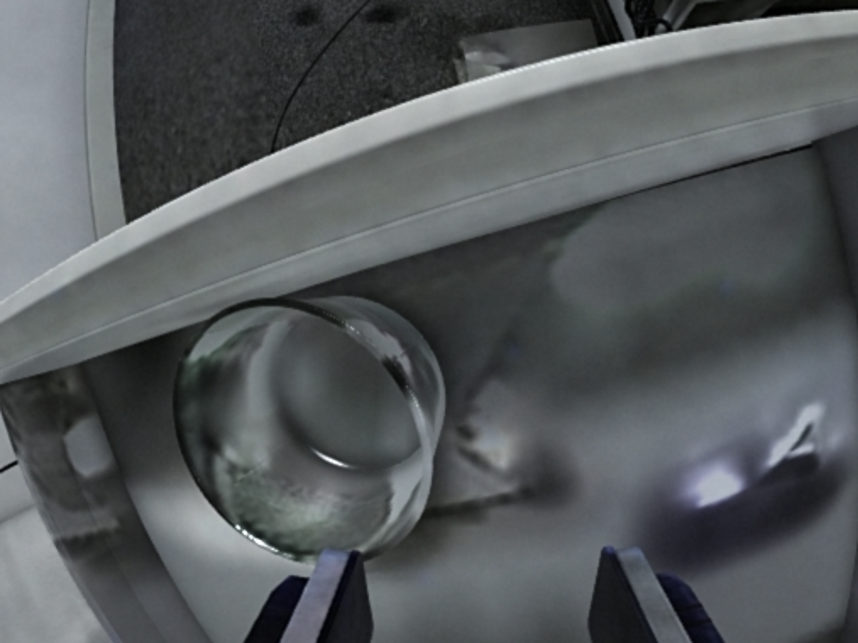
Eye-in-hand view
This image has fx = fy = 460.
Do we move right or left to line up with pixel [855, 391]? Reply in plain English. Confirmed: right.
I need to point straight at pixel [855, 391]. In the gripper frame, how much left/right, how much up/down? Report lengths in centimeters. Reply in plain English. Move 21.9cm right and 2.0cm down.
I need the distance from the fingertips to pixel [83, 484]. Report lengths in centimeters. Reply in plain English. Something like 32.3cm.
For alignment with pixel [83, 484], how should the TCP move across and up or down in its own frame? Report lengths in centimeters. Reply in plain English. Go 27.2cm left and 10.1cm down.
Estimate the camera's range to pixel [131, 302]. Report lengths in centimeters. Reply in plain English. Close to 9.4cm.
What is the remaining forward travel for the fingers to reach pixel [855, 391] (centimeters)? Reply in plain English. Looks like 12.6cm.
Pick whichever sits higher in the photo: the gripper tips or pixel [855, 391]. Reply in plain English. Pixel [855, 391] is higher in the photo.
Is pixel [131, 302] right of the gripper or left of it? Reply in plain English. The answer is left.
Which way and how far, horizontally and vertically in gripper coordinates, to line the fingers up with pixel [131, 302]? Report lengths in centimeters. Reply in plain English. It's 8.7cm left and 4.9cm up.
